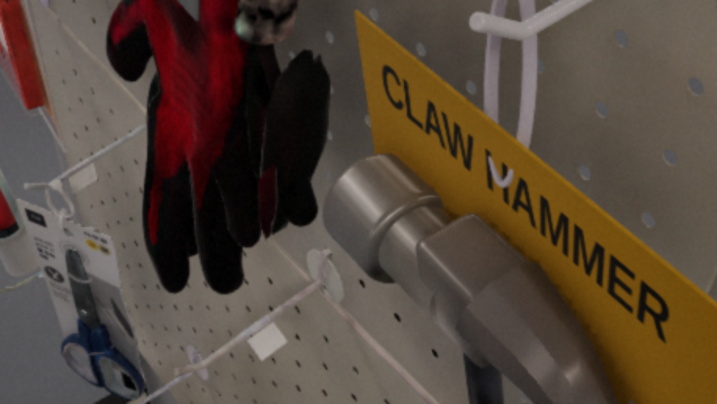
<question>Length of the straight line joining the blue scissors at (88, 334) and the hammer at (642, 375)?</question>
<answer>22.5 in</answer>
<question>Work out how far point (363, 259) is from point (528, 226).</question>
<answer>2.2 in</answer>
<question>The hammer at (642, 375) and the blue scissors at (88, 334): which of them is farther from the lens?</question>
<answer>The blue scissors</answer>
<question>Camera distance of point (329, 276)?</question>
<answer>22.0 in</answer>
<question>How much farther into the scene does point (180, 318) lie than point (684, 68)?</question>
<answer>21.7 in</answer>
<question>camera to point (528, 226) longer than camera to point (363, 259)?</question>
<answer>Nope</answer>
